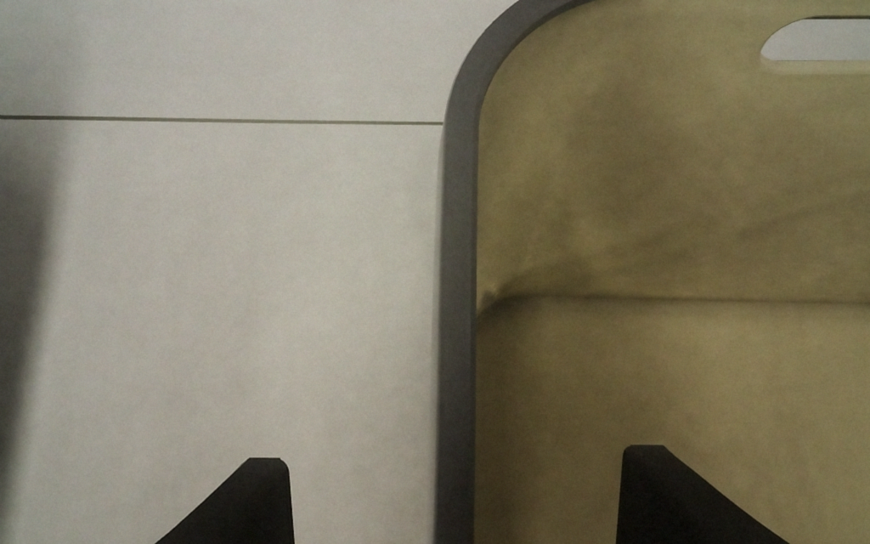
fingertip offset to the point at (x=493, y=94) ... 1.1 centimeters to the right, then 5.2 centimeters up, then 8.9 centimeters forward
the point at (x=15, y=168) L-R distance from jaws ... 20.9 centimeters to the left
side offset from the gripper to the point at (x=408, y=512) ... 1.5 centimeters to the left
the point at (x=15, y=168) camera distance ... 38.6 centimeters
forward distance from fingertips along the approach axis to the point at (x=408, y=512) ... 19.1 centimeters
